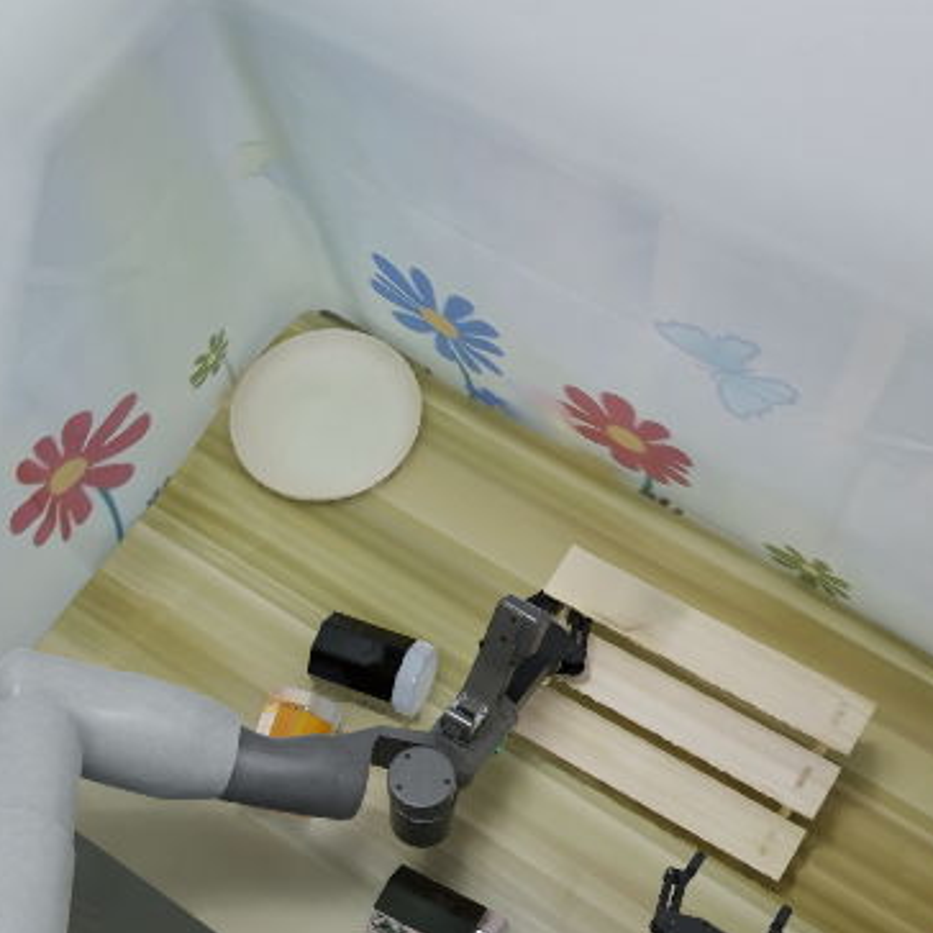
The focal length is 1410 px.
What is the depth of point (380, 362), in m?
1.563
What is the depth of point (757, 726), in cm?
127.4
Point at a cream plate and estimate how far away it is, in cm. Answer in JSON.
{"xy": [308, 411], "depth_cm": 155.8}
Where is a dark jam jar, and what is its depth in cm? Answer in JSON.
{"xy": [403, 921], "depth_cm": 127.5}
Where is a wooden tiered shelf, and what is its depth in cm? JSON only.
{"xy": [736, 657], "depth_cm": 125.4}
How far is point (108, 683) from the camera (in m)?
1.092
